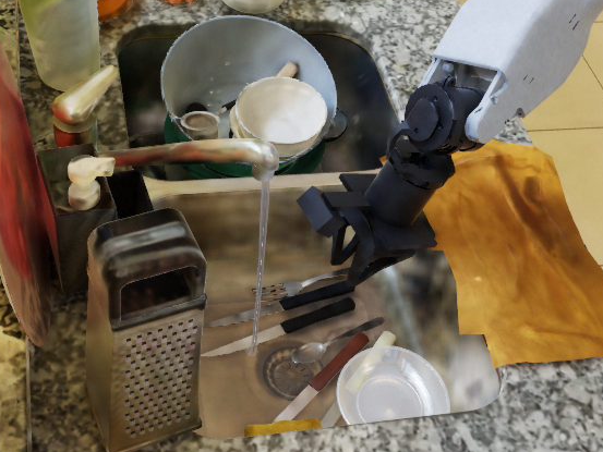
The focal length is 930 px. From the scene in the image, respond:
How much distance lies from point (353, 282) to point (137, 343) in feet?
1.171

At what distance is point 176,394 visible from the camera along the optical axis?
75.9cm

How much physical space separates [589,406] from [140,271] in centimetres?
47.8

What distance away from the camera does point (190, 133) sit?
113.4 cm

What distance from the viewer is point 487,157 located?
3.547ft

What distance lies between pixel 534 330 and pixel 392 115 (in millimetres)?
362

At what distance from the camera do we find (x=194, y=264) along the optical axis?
0.650 meters

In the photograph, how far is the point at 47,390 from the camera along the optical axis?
0.817 meters

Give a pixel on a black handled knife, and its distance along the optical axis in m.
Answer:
[298, 325], 1.074 m

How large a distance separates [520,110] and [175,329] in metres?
0.394

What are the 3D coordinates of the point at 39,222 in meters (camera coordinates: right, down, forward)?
(-0.259, -0.003, 0.917)

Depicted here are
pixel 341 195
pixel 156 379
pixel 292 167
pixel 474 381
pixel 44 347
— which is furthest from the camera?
pixel 292 167

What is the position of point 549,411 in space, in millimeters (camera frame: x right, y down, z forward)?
(230, 172, 878)

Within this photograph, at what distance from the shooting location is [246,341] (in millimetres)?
1054

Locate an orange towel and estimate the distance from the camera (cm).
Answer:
(515, 281), 96.7 cm

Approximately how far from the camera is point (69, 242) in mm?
831

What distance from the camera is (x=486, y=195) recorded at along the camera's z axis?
3.443 feet

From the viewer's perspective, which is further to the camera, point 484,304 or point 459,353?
point 459,353

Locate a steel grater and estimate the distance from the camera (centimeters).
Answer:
(129, 307), 67.5 centimeters

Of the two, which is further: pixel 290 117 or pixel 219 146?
pixel 290 117

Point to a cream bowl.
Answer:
(282, 112)
